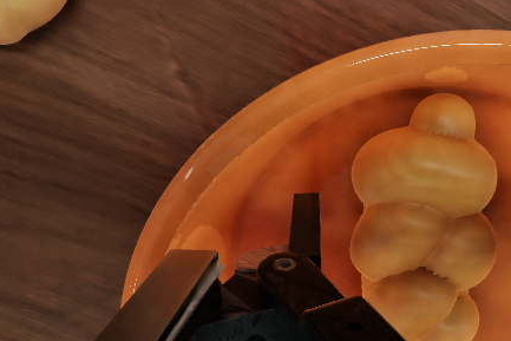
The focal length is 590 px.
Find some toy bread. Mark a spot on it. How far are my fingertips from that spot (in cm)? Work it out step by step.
Where the fingertips would meet: at (421, 213), depth: about 17.3 cm
Toy bread: at (403, 197), depth: about 14.8 cm
Forward = object depth - fingertip depth = 14.8 - 17.3 = -2.5 cm
Right of the fingertips: about -0.8 cm
Down from the fingertips: about -0.6 cm
Straight-line distance = sqrt(forward^2 + right^2 + down^2) = sqrt((-2.5)^2 + (-0.8)^2 + (-0.6)^2) = 2.7 cm
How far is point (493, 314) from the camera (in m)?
0.192
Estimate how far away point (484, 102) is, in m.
0.165
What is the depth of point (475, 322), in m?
0.168
